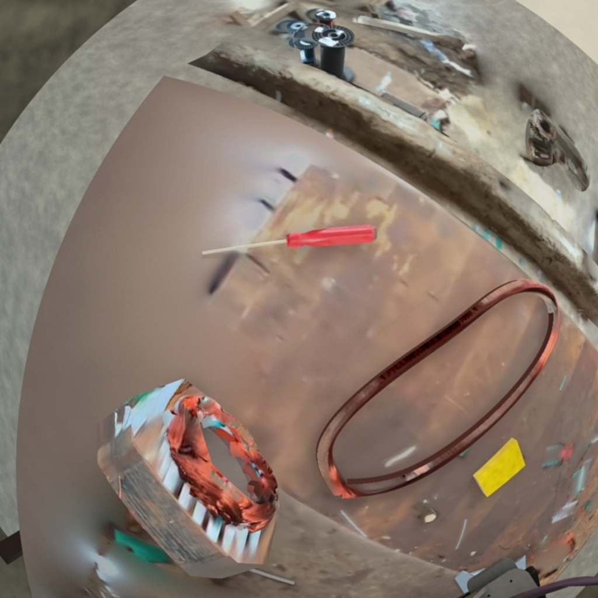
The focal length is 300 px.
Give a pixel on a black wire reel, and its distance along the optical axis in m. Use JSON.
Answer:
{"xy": [334, 49], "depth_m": 0.915}

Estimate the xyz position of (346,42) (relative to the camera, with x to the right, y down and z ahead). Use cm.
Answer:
(19.0, -102.3, 86.4)

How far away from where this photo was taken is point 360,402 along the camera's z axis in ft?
0.715

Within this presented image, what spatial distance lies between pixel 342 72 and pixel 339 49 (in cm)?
16.0

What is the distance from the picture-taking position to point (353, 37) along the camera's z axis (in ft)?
2.843

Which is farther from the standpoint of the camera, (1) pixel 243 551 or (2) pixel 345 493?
(2) pixel 345 493

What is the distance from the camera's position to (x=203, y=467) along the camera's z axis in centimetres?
13.9

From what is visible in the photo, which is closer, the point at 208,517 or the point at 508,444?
the point at 208,517

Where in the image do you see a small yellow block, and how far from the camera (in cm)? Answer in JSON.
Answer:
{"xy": [497, 464], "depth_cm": 20.7}

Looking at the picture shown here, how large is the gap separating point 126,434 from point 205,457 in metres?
0.046

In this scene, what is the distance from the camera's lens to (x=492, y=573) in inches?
4.81

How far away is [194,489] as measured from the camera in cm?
13.2

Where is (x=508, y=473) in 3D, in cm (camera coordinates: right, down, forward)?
(20.6, 17.2, 20.5)

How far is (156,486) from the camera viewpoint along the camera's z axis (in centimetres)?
12.3

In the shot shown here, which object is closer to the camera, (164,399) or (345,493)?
(164,399)

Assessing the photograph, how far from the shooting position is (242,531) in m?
0.142

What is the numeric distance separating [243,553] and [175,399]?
0.376 ft

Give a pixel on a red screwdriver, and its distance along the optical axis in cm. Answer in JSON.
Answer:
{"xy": [333, 236], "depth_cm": 23.1}

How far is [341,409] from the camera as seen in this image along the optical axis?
222mm

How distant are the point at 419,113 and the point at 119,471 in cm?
137.8
